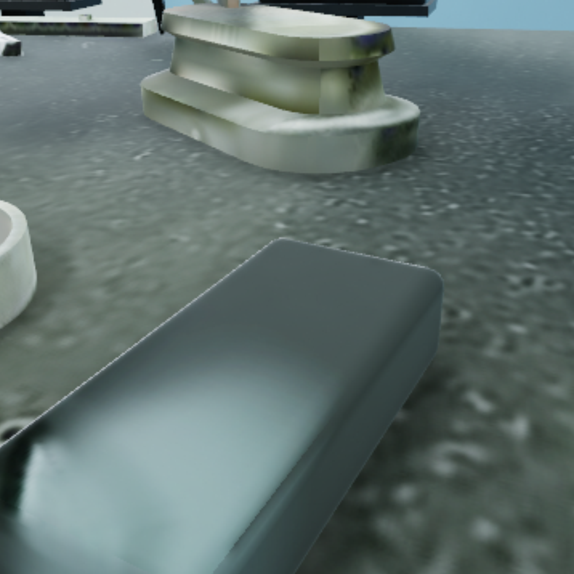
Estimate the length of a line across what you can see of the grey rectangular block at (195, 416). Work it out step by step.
Actual size ≈ 5.5 cm
Endpoints: (112, 362), (336, 507)
Size in the image = √((336 − 112)² + (507 − 362)²) = 267 px
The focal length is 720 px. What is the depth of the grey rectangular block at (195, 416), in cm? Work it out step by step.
Distance from the camera = focal length × actual size / size in the image = 720 × 5.5 / 267 = 14.8 cm
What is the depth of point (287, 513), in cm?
12.4
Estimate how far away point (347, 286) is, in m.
0.182
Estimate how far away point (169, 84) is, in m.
0.435
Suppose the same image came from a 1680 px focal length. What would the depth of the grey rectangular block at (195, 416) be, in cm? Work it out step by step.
Distance from the camera = focal length × actual size / size in the image = 1680 × 5.5 / 267 = 34.6 cm
